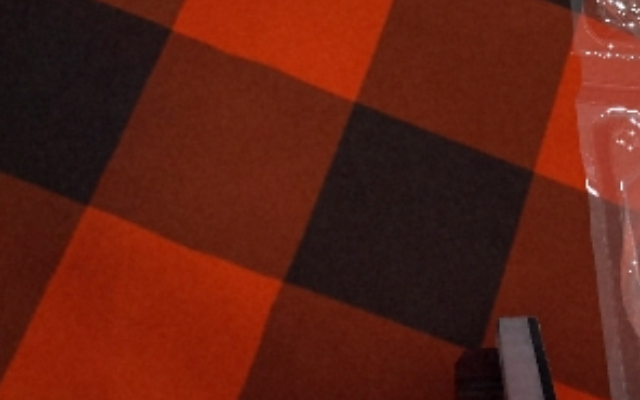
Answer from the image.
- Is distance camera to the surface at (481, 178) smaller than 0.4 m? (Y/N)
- Y
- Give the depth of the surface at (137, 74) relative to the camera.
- Approximately 0.21 m
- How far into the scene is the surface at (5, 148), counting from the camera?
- Approximately 0.20 m
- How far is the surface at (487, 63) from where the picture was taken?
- Approximately 0.22 m
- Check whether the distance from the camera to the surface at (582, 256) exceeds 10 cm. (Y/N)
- Y
